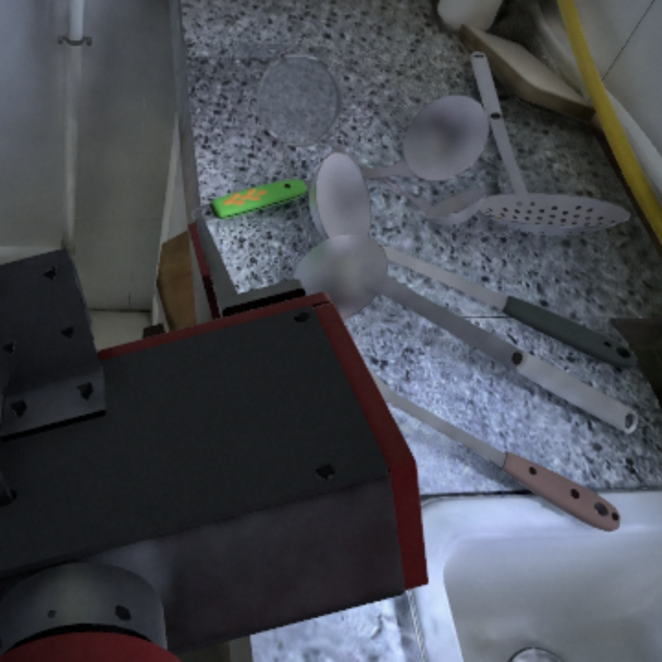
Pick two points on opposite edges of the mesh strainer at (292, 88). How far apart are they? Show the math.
Physical size ≈ 9.6 cm
Opposite edges: (278, 59), (319, 141)
Size in the image = √((319 - 278)² + (141 - 59)²) = 92 px
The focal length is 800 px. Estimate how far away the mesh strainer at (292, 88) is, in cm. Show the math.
Depth = focal length × physical size / size in the image = 800 × 9.6 / 92 = 83.5 cm
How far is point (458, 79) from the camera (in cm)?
96.5
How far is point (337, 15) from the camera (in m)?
1.008
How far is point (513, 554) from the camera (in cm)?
65.6
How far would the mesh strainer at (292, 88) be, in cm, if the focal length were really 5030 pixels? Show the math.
Depth = focal length × physical size / size in the image = 5030 × 9.6 / 92 = 524.9 cm
